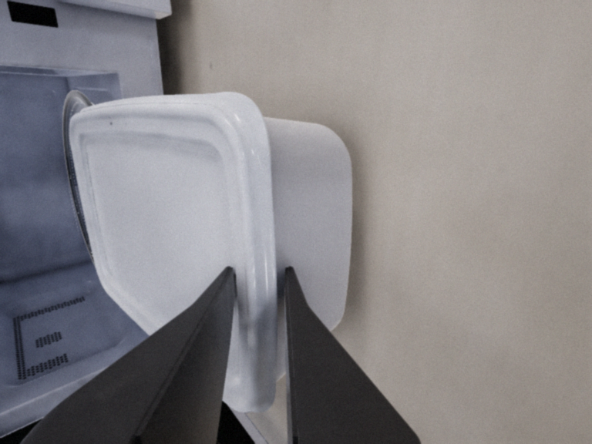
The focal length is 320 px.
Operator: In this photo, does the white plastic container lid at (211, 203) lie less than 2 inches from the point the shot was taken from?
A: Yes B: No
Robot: B
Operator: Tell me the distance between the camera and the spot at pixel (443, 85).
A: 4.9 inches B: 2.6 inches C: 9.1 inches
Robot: A
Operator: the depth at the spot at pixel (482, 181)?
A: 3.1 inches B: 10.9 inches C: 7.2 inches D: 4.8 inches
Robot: D
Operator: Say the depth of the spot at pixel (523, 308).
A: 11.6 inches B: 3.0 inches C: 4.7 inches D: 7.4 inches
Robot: C
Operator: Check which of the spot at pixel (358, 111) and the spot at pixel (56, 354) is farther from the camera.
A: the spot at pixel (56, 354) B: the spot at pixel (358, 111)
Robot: A
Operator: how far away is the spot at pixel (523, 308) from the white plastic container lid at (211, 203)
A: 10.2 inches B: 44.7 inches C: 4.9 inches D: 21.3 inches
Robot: C
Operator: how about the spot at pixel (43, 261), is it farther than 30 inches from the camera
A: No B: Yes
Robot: A
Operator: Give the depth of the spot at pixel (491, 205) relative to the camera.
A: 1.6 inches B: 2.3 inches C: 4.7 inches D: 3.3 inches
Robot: C
